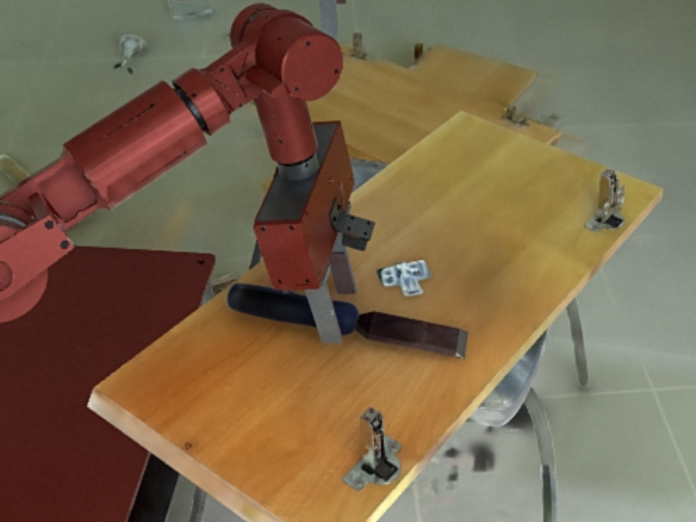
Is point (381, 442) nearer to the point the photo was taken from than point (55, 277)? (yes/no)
yes

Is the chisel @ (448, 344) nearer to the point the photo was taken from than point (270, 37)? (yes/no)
no

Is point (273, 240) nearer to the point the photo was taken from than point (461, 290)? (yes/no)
yes

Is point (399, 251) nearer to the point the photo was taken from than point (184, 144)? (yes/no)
no

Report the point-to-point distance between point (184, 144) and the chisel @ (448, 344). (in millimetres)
368 millimetres

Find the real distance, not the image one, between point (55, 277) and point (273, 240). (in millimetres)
655 millimetres

